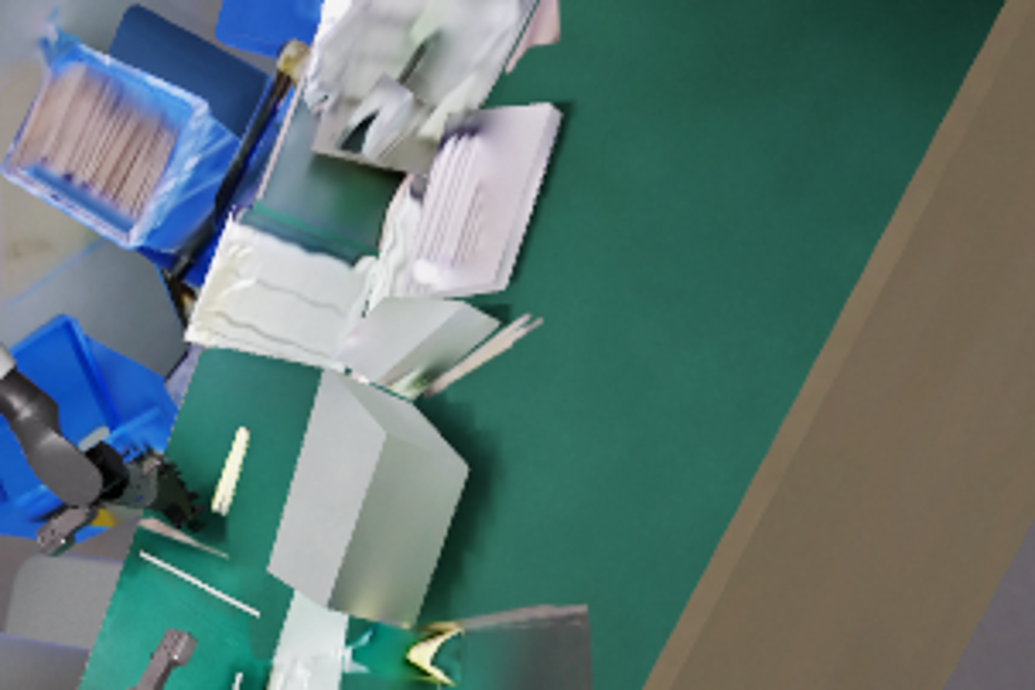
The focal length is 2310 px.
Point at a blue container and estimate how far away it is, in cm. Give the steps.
Position in the image: (158, 182)
Endpoints: (30, 107), (214, 199)
Size in the image = sqrt((214 - 30)^2 + (199 - 107)^2) = 206 px
Physical size ≈ 35.1 cm
Depth = focal length * physical size / size in the image = 2310 * 35.1 / 206 = 393.6 cm
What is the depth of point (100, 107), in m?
3.990
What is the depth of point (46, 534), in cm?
312.8
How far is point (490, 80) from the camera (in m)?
3.242
